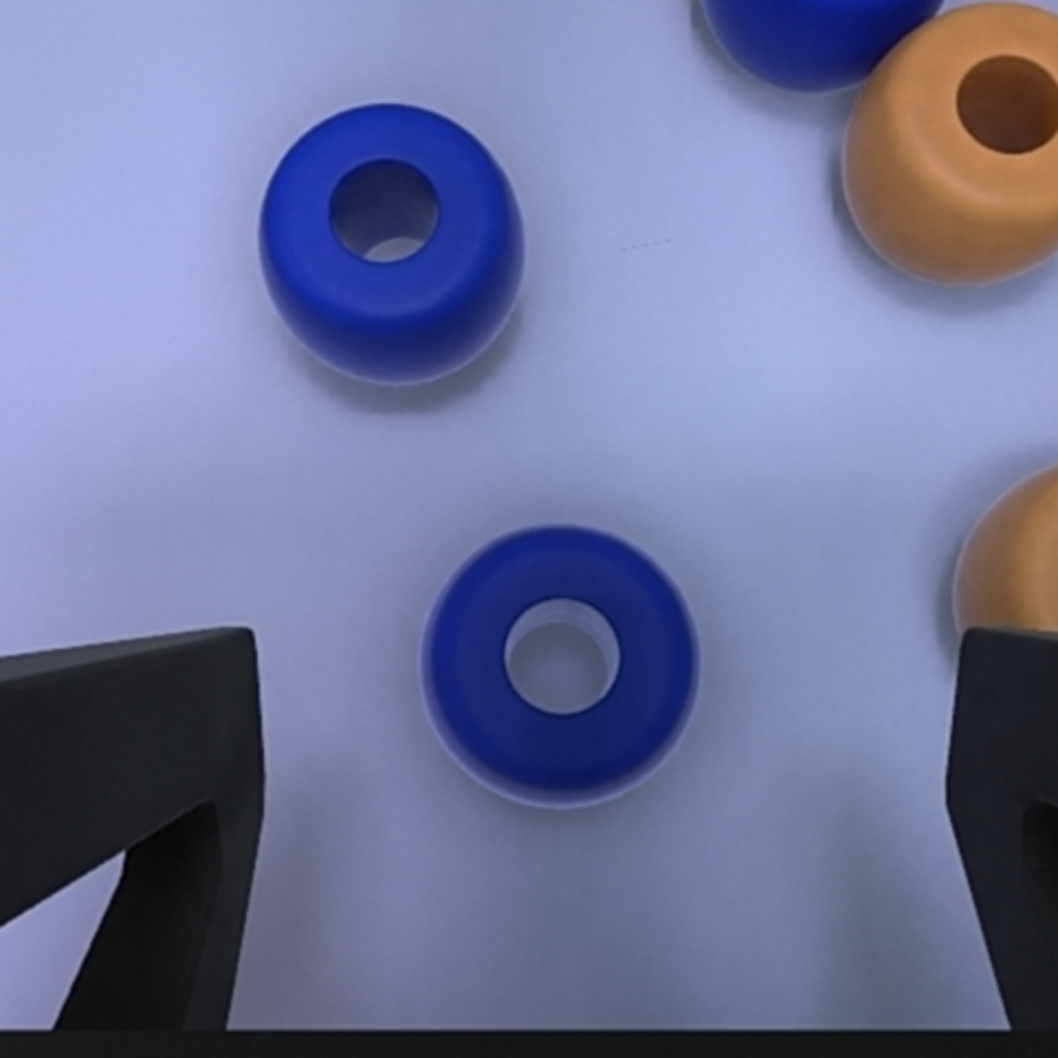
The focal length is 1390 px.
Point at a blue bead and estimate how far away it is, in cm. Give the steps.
Location: (496, 586)
Edges: (459, 565), (659, 765)
Size in the image = sqrt((659 - 459)^2 + (765 - 565)^2) = 283 px
True size ≈ 2.7 cm
Depth = focal length * true size / size in the image = 1390 * 2.7 / 283 = 13.3 cm
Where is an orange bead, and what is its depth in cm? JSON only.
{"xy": [929, 170], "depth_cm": 14.1}
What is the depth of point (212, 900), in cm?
8.6
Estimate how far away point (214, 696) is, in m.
0.09
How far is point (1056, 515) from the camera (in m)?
0.13
